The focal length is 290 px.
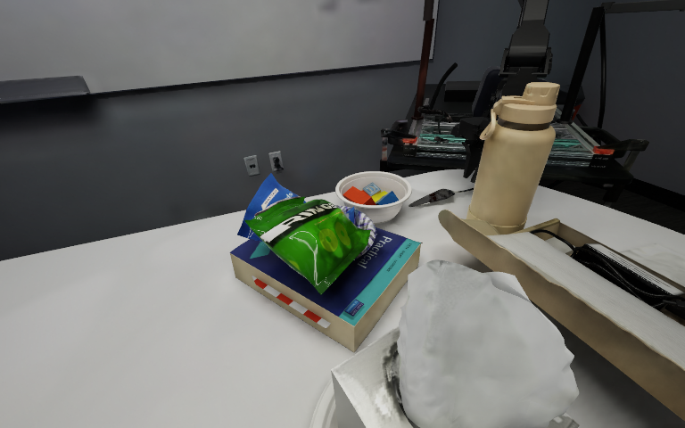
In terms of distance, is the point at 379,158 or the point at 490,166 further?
the point at 379,158

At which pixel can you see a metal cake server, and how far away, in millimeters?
[425,199], 644 millimeters

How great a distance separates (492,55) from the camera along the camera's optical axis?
1884 millimetres

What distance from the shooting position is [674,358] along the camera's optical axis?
10.14 inches

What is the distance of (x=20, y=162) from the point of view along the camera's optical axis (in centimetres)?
132.2

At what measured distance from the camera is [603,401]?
0.986ft

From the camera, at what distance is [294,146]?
173.1cm

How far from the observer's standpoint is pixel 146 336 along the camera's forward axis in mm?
393

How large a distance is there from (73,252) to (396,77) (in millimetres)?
1704

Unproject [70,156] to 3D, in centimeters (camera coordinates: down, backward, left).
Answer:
(-27.5, -137.5, 129.8)

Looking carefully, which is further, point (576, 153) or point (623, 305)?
point (576, 153)

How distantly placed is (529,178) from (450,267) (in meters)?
0.38

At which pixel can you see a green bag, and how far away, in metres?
(311, 254), 0.344 metres

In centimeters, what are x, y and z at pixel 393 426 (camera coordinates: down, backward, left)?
(13.2, -17.8, -3.2)

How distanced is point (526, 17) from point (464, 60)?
148.5 cm

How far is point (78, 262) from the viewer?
0.53 m

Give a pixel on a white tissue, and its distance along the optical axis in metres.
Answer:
[483, 374], 0.155 metres

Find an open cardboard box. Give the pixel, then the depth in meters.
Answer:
[605, 331], 0.241 meters

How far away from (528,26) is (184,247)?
30.38 inches

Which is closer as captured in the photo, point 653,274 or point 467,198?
point 653,274

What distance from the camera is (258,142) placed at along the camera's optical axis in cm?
164.4
